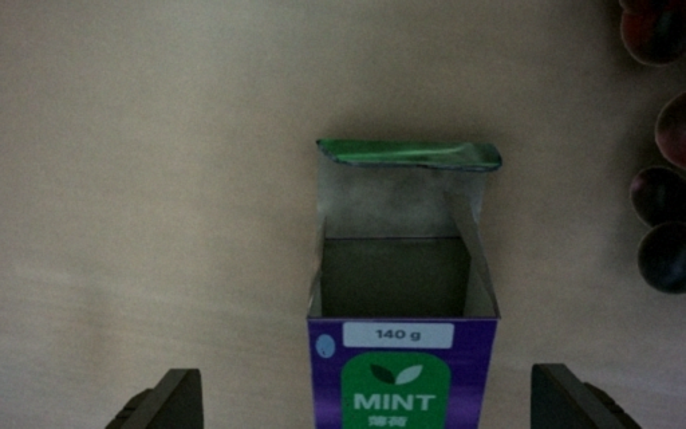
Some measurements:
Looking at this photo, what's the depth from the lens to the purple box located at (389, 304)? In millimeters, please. 209 millimeters
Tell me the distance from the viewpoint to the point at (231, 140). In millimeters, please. 174 millimeters
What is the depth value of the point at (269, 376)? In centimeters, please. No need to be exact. 24 centimeters
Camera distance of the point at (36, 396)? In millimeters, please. 248 millimeters
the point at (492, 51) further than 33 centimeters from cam no
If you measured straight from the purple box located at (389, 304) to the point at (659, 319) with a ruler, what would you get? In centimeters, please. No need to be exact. 10 centimeters
